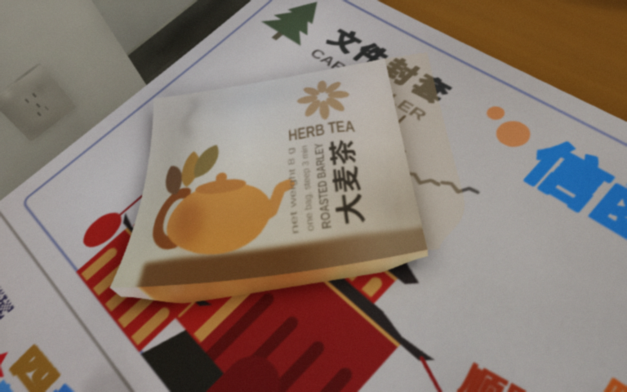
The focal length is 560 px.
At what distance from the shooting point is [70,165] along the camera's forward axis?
0.745 feet

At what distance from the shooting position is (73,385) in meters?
0.176

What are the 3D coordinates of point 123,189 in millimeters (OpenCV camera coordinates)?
(-73, -2, 215)

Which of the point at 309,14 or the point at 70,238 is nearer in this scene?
the point at 70,238

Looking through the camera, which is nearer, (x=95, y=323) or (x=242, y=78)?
(x=95, y=323)

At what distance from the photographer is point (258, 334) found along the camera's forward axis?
0.173 meters

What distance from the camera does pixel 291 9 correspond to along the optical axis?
0.825 ft

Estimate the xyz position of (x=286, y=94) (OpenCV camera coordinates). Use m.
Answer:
(-0.010, -0.039, 0.213)

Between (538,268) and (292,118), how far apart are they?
9.7 cm

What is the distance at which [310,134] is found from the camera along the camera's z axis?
0.650ft

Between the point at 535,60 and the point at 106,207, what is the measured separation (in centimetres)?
17.2

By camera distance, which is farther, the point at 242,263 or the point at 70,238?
the point at 70,238

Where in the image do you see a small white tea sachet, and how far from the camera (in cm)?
(211, 233), 17.9 cm

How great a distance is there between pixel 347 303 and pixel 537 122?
0.092 m

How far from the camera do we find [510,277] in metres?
0.167

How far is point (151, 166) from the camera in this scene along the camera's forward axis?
0.686ft

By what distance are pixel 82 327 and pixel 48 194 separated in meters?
0.063

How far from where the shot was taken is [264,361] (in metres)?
0.168
